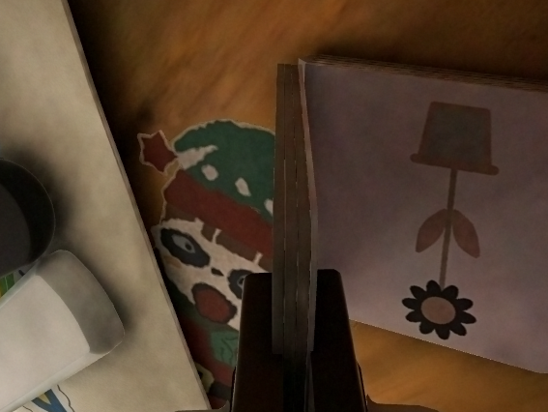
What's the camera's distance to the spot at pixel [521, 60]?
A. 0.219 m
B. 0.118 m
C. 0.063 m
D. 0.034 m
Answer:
B. 0.118 m
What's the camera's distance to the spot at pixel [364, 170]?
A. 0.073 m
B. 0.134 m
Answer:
B. 0.134 m
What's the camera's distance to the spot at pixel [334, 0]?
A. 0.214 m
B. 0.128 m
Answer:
B. 0.128 m
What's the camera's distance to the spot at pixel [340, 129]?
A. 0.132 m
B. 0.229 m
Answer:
A. 0.132 m
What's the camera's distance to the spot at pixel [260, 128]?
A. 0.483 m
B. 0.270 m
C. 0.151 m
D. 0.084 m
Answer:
C. 0.151 m
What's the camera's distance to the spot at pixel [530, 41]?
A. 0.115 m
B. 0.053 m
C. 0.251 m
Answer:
A. 0.115 m
